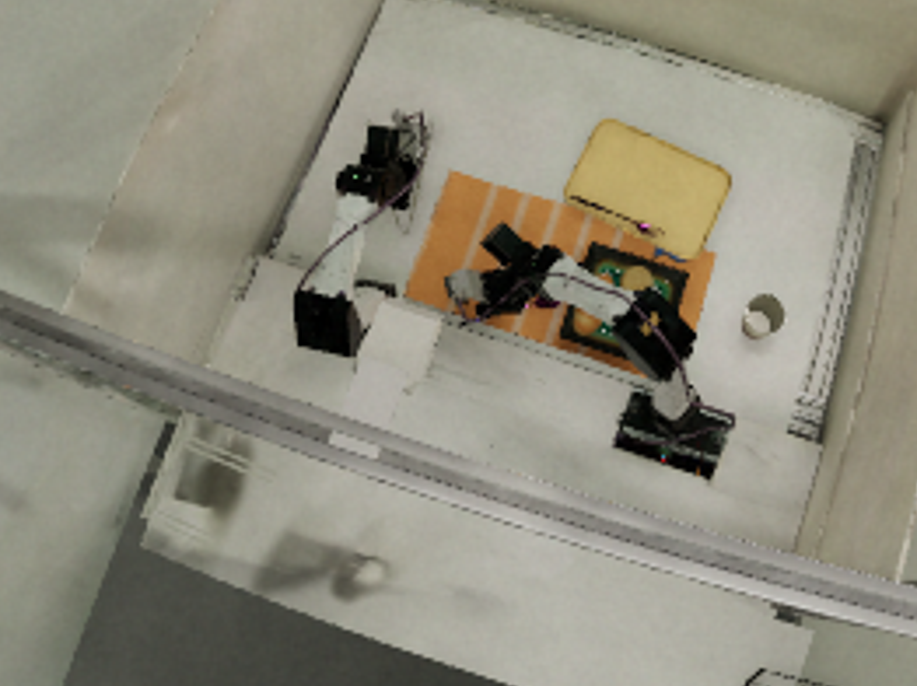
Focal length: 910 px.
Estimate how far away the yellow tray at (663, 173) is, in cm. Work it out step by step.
Physical size ≈ 31.0 cm
Opposite edges: (581, 156), (717, 219)
Size in the image = √((717 − 581)² + (219 − 156)²) = 150 px
Distance = focal length × physical size ÷ size in the image = 910 × 31.0 ÷ 150 = 188.1 cm
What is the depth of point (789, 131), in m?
1.782
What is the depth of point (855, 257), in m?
1.691
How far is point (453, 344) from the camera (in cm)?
176.2
